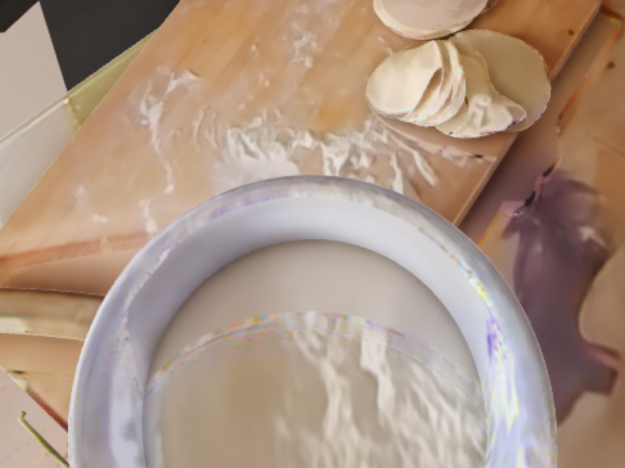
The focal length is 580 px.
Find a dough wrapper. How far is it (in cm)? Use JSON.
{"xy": [400, 79], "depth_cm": 41.6}
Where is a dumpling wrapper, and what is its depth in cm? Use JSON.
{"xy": [418, 3], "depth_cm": 44.1}
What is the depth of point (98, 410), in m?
0.31
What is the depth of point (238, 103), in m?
0.46
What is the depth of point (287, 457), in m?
0.32
